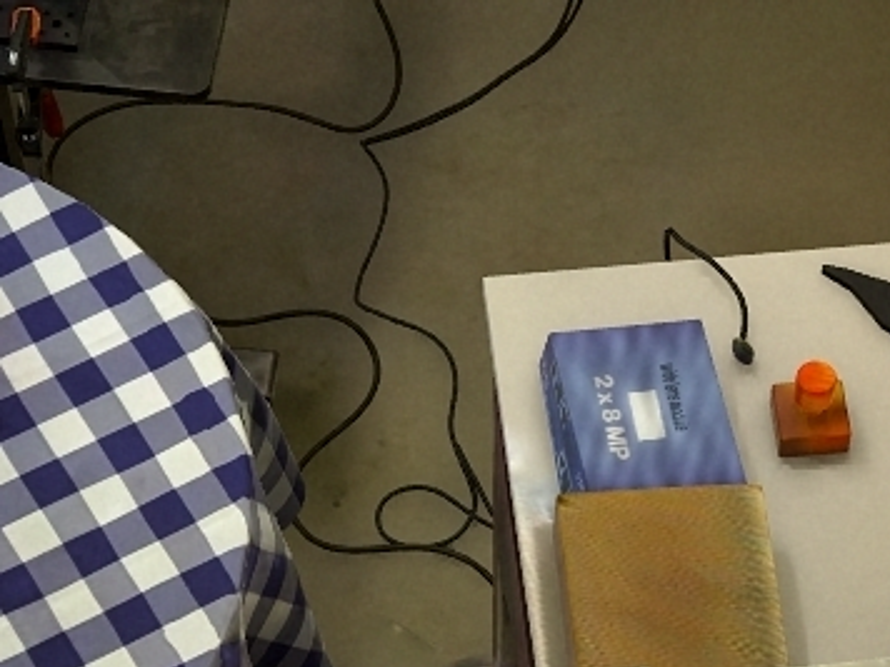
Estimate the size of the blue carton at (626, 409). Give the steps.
True size ≈ 16.1 cm
Edges: (557, 416), (724, 401)
Apparent size = √((724 − 557)² + (416 − 401)²) = 168 px
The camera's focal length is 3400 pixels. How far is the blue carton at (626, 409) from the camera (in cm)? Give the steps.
Distance = focal length × true size / apparent size = 3400 × 16.1 / 168 = 325.8 cm
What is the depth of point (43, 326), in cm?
335.1
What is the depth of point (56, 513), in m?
3.248
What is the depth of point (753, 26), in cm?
451.4
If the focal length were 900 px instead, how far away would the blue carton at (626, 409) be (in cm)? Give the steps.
Distance = focal length × true size / apparent size = 900 × 16.1 / 168 = 86.3 cm
